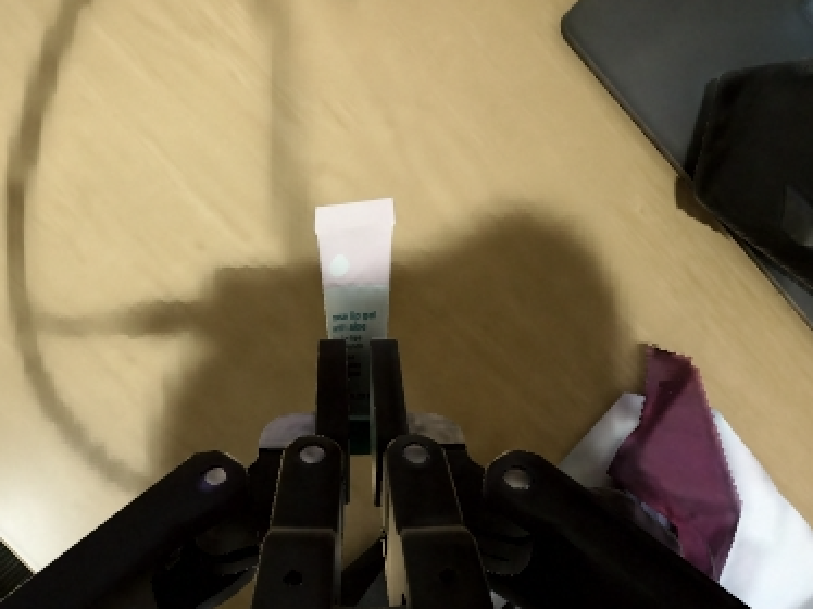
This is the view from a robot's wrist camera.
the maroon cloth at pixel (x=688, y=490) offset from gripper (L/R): Right: 0.154 m
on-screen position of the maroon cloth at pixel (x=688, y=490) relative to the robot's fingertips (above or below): Below
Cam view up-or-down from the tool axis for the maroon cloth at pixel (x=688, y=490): Down
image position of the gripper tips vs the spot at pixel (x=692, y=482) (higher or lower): Higher
